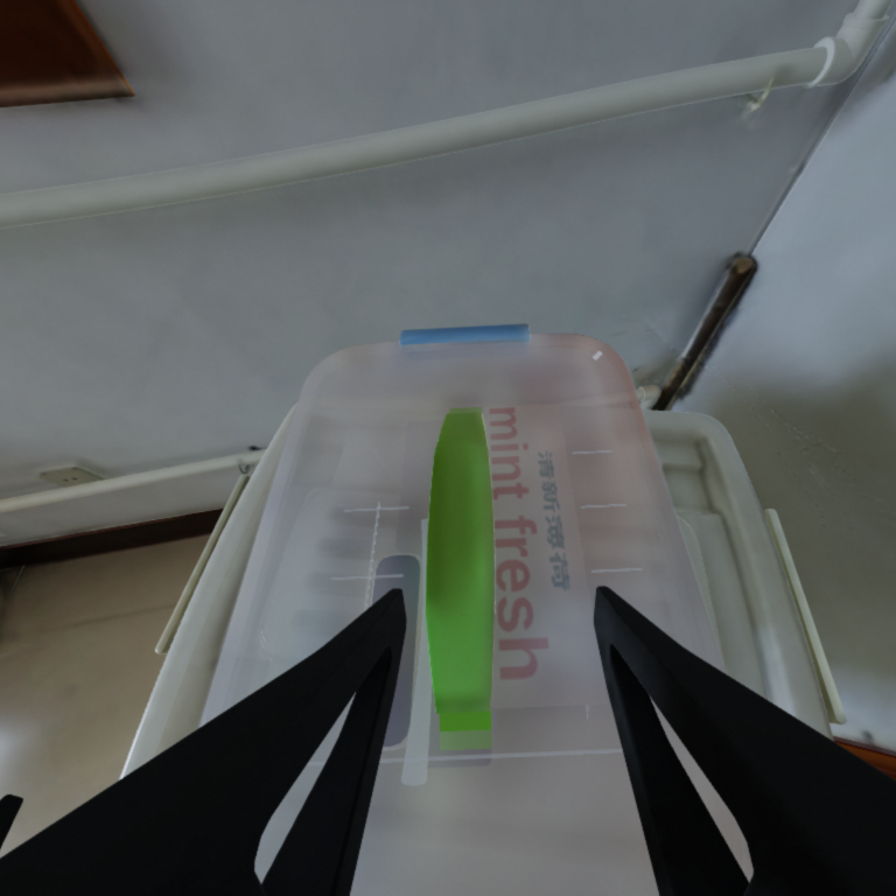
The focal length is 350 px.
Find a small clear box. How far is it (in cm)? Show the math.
Pixel: (447, 336)
Opposite edges: (400, 339), (529, 332)
Apparent span = √((529 − 400)² + (339 − 332)²) = 129 px
Physical span ≈ 8.2 cm
Depth = focal length × physical span / apparent span = 350 × 8.2 / 129 = 22.2 cm
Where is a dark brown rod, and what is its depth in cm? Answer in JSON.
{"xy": [712, 314], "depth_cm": 61.7}
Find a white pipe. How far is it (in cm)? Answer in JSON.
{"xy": [684, 84], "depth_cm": 33.6}
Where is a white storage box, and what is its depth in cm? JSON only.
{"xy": [802, 604], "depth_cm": 28.7}
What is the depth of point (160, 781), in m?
0.042
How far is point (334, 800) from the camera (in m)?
0.072
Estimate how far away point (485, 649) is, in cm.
12.7
